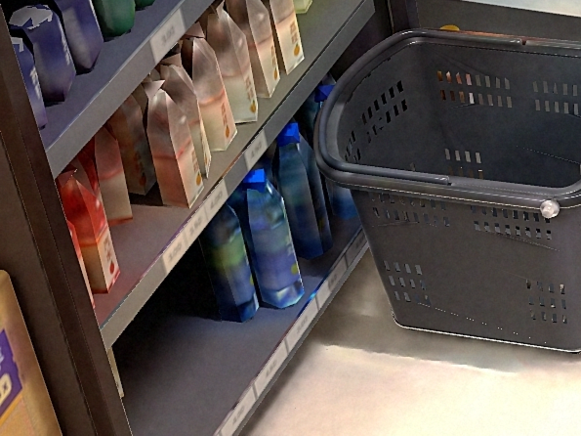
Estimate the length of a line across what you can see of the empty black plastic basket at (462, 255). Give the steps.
Physical size ≈ 47.5 cm
Opposite edges: (463, 336), (506, 35)
Size in pixels = sqrt((506 - 463)^2 + (336 - 35)^2) = 304 px
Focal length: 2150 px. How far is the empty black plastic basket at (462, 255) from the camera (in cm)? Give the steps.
Distance from the camera = focal length * physical size / size in pixels = 2150 * 47.5 / 304 = 335.9 cm
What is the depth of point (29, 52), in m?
2.656
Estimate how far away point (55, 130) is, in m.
2.699
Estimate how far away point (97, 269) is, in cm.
287.8
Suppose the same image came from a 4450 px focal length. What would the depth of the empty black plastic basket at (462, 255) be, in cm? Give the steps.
Distance from the camera = focal length * physical size / size in pixels = 4450 * 47.5 / 304 = 695.3 cm
